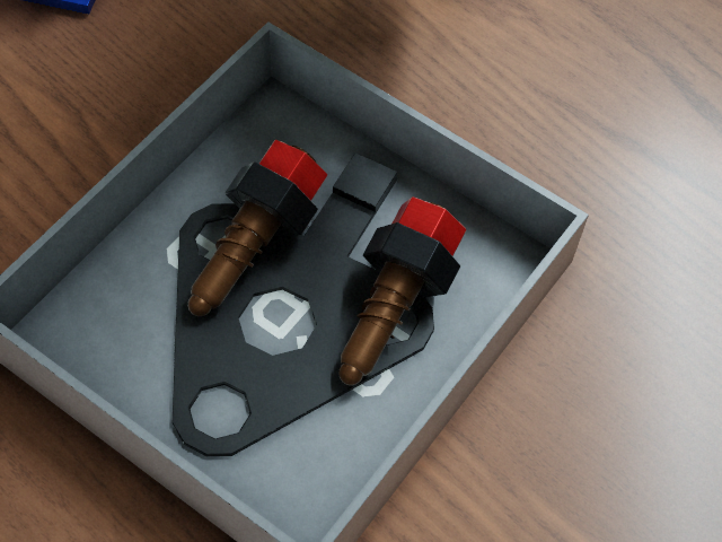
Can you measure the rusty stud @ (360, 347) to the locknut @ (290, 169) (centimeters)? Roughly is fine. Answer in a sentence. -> The distance from the rusty stud @ (360, 347) to the locknut @ (290, 169) is 9 cm.
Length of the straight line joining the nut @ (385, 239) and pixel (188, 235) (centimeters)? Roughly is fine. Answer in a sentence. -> The distance separating the nut @ (385, 239) and pixel (188, 235) is roughly 10 cm.
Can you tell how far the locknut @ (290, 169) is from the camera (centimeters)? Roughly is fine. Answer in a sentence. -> The distance between the camera and the locknut @ (290, 169) comes out to 59 cm.
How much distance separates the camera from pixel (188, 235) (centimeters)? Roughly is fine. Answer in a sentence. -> Pixel (188, 235) sits 61 cm from the camera.
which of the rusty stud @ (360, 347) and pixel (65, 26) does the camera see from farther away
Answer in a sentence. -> Of the rusty stud @ (360, 347) and pixel (65, 26), the one with the larger depth is pixel (65, 26).
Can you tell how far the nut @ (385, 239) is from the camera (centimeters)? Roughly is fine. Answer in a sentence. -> The depth of the nut @ (385, 239) is 57 cm.
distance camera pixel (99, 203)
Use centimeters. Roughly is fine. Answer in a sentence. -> Along the camera's viewing axis, pixel (99, 203) is 59 cm out.
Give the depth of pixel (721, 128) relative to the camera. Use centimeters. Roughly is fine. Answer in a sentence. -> The distance from the camera to pixel (721, 128) is 67 cm.
